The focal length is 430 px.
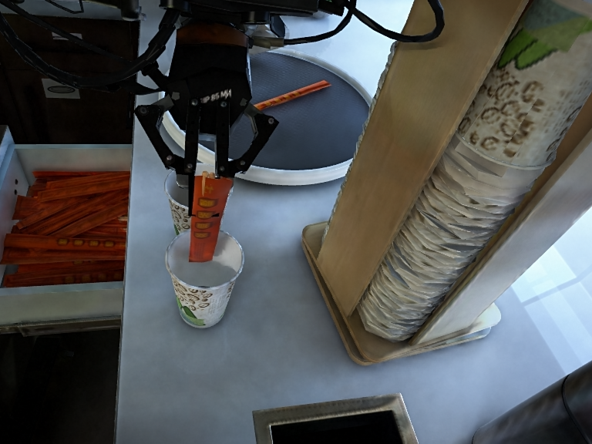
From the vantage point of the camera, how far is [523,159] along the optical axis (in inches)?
13.53

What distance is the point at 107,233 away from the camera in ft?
2.574

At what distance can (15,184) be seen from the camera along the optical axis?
0.789 m

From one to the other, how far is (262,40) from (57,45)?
100.8 centimetres

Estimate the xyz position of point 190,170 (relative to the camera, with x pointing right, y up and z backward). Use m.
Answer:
(-0.095, 0.046, -0.379)

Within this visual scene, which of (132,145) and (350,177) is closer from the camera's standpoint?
(350,177)

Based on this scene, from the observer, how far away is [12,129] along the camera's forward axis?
1.292m

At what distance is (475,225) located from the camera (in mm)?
397

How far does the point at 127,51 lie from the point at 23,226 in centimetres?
66.5

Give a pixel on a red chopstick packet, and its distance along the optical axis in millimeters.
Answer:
(207,206), 364 millimeters

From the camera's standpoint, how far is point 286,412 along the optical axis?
504 millimetres

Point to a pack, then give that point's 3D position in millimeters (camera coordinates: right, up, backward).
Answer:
(76, 242), at (-393, -36, -745)

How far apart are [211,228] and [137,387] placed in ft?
0.728

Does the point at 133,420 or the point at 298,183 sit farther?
the point at 298,183

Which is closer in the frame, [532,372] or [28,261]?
[532,372]

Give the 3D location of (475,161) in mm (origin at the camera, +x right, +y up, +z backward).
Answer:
(144, 49, -360)

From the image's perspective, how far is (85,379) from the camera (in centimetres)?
128.8

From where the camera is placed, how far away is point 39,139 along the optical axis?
1302mm

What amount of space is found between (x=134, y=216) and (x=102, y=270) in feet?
0.482
